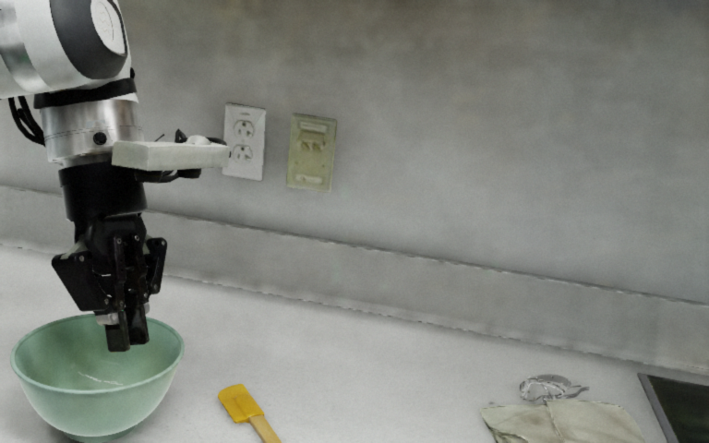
**Question:** Which one is more distant from the lens: the spot at pixel <331, 358> or the spatula at <249, 413>? Use a full sentence.
**Answer:** Seen from the camera, of the spot at pixel <331, 358> and the spatula at <249, 413> the further one is the spot at pixel <331, 358>.

**Question:** Give the depth of the spot at pixel <58, 0> relative to the camera. (in centimeters) Use a full sentence.
**Answer:** The spot at pixel <58, 0> lies at roughly 49.2 cm from the camera.

**Question:** Which is the closer of the two, the spot at pixel <236, 91> or the spot at pixel <362, 402>? Use a full sentence.
**Answer:** Of the spot at pixel <362, 402> and the spot at pixel <236, 91>, the one nearer the lens is the spot at pixel <362, 402>.

